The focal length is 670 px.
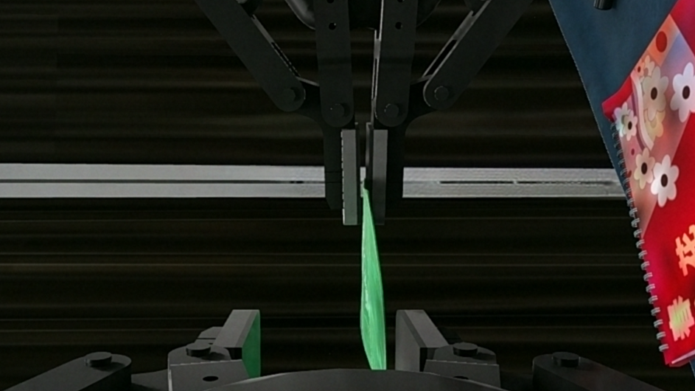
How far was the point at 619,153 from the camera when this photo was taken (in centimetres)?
52.9

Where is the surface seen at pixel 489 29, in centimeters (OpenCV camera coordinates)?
(5.0, -5.9, 24.1)

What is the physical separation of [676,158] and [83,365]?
42.0 centimetres

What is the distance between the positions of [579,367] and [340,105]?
141mm

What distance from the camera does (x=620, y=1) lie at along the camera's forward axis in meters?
0.56

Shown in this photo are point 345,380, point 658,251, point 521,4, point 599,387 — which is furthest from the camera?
point 658,251

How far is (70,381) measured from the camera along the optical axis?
0.12 metres

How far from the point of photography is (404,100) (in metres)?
0.25

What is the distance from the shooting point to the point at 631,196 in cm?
51.3

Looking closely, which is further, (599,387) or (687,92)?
(687,92)

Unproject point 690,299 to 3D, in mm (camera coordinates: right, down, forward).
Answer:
(214, 65, 430)

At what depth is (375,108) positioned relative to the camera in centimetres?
24.6

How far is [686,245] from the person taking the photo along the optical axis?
435 millimetres

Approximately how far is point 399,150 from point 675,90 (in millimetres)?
280

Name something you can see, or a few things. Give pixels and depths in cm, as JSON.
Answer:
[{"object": "green packet", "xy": [376, 336], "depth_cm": 20.0}]

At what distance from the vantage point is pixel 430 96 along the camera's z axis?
246mm

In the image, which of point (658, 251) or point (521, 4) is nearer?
point (521, 4)

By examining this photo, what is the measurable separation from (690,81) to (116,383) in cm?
41.7
